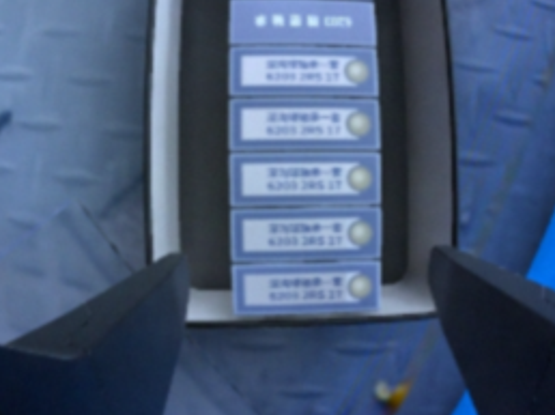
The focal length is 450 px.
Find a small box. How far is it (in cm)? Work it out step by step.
Location: (302, 222)
Opposite edges: (230, 234), (380, 232)
Size in pixels = √((380 − 230)² + (234 − 232)²) = 150 px
True size ≈ 4.5 cm
Distance = focal length × true size / size in pixels = 450 × 4.5 / 150 = 13.5 cm
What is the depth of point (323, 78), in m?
0.130
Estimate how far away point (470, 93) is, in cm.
18.3
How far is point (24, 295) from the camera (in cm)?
15.5
